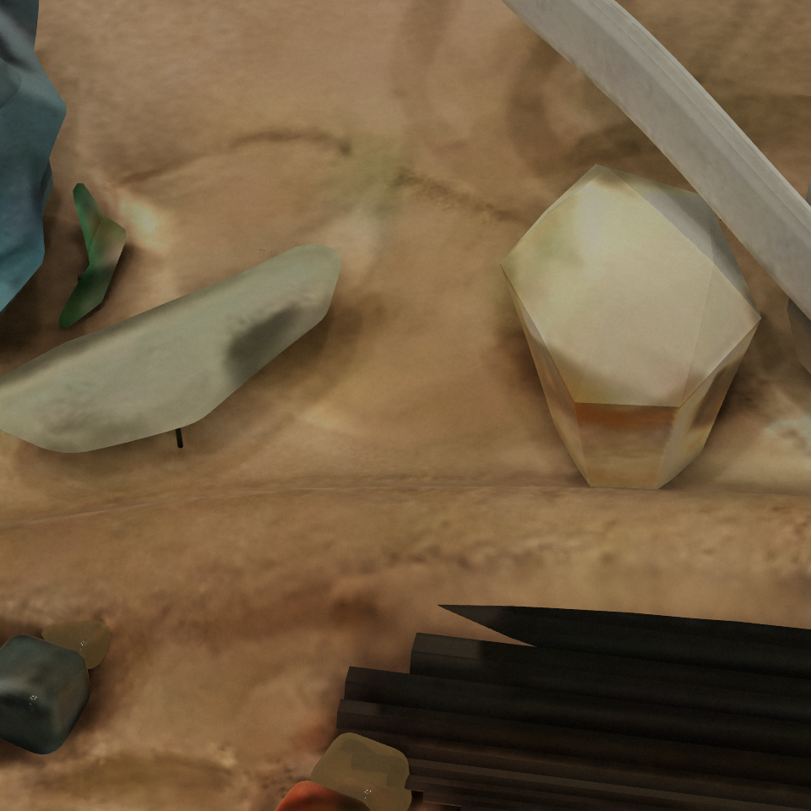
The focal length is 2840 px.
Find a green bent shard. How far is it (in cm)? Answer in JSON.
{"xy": [107, 253], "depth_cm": 52.8}
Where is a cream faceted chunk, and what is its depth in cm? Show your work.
Position in the image: (645, 363)
Opposite edges: (575, 182), (695, 456)
Size in the image = √((695 - 575)² + (456 - 182)²) = 299 px
Physical size ≈ 5.1 cm
Distance = focal length · physical size / size in the image = 2840 · 5.1 / 299 = 48.4 cm
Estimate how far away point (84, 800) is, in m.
0.433
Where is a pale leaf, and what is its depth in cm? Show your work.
Position in the image: (46, 394)
Opposite edges: (19, 438), (327, 310)
Size in the image = √((327 - 19)² + (438 - 310)²) = 334 px
Physical size ≈ 5.8 cm
Distance = focal length · physical size / size in the image = 2840 · 5.8 / 334 = 49.3 cm
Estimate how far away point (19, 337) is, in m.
0.519
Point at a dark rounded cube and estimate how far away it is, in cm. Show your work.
Position in the image: (29, 666)
Opposite edges: (54, 624), (54, 751)
Size in the image = 751 - 624 = 127 px
Physical size ≈ 2.0 cm
Distance = focal length · physical size / size in the image = 2840 · 2.0 / 127 = 44.7 cm
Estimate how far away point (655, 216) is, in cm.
47.3
